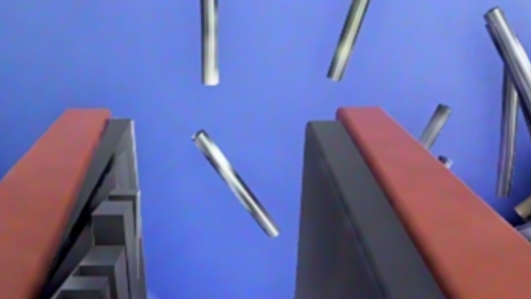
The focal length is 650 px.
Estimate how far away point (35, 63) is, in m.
0.101
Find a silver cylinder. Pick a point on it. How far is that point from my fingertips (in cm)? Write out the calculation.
Where the fingertips would meet: pixel (224, 239), depth ≈ 6.6 cm
Silver cylinder: pixel (226, 174), depth ≈ 10.8 cm
Ahead = object depth − fingertip depth = 10.8 − 6.6 = 4.2 cm
Right of the fingertips ≈ 0.0 cm
Down from the fingertips ≈ -1.1 cm
Total distance = √(ahead² + right² + down²) = √(4.2² + 0.0² + (-1.1)²) = 4.3 cm
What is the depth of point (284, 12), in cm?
9.8
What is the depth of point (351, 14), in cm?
9.7
